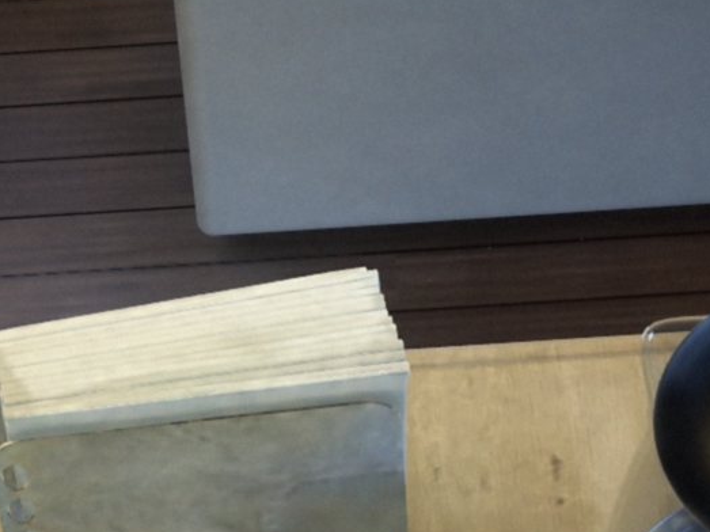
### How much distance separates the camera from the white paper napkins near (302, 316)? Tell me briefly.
The camera is 1.26 m from the white paper napkins near (302, 316).

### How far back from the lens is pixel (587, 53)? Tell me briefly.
Estimated at 2.43 m.

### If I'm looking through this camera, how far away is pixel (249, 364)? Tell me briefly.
It's about 1.24 m away.

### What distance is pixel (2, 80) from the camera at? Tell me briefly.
Around 2.77 m.

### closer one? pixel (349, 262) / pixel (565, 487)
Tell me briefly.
Pixel (565, 487), it seems.

